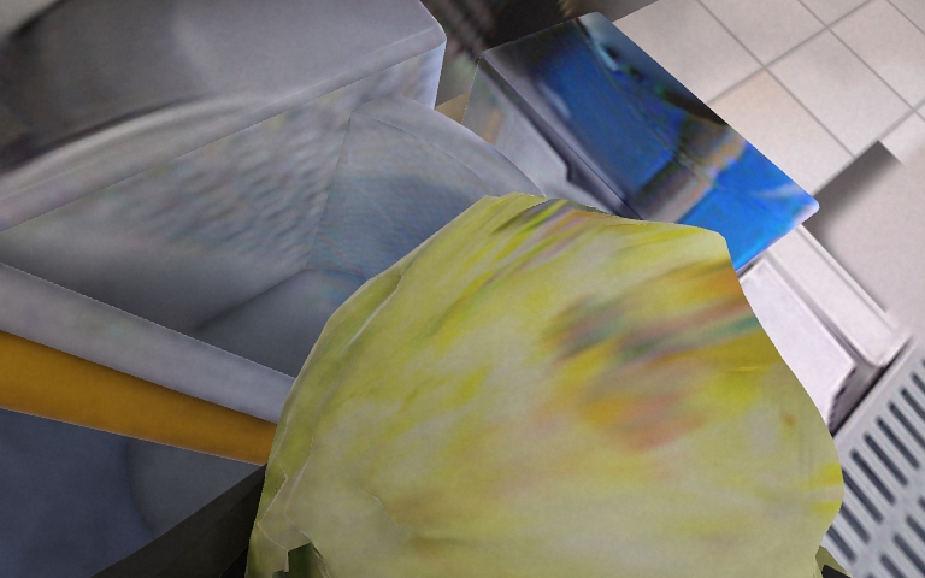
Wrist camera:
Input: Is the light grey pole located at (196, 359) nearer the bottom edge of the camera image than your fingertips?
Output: no
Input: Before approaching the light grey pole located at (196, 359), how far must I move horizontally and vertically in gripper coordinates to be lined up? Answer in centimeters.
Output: 12.2 centimeters left; 3.1 centimeters down
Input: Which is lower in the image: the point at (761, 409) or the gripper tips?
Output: the gripper tips
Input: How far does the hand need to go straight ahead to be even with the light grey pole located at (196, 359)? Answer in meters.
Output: 0.106 meters
